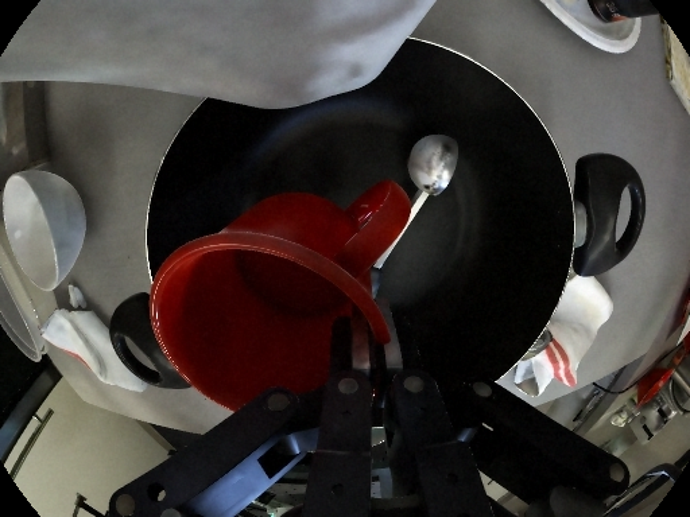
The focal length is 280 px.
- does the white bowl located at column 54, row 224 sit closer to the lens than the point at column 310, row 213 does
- no
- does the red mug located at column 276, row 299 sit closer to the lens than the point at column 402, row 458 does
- no
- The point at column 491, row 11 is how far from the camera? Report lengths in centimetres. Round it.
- 14 cm
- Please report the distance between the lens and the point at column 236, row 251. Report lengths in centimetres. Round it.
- 16 cm
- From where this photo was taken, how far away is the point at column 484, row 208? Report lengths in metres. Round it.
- 0.20 m
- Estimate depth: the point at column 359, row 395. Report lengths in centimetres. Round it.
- 6 cm
